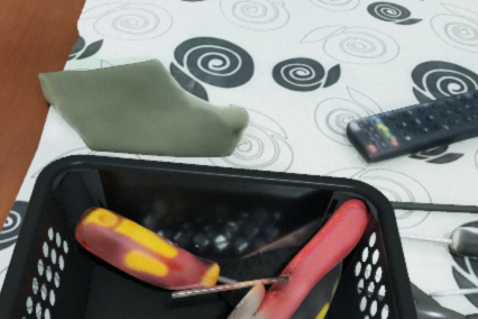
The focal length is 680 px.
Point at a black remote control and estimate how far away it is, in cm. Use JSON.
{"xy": [430, 116], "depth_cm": 50.9}
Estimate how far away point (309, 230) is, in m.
0.392
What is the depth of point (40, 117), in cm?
51.0
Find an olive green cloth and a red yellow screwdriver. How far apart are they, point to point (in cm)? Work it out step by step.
Olive green cloth: at (145, 112), depth ≈ 51.6 cm
Red yellow screwdriver: at (127, 255), depth ≈ 36.6 cm
Gap across the image ≈ 10.9 cm
Depth gap = 51.6 - 36.6 = 15.0 cm
Distance = √(gap across the image² + depth gap²) = √(10.9² + 15.0²) = 18.5 cm
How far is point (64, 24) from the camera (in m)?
0.598
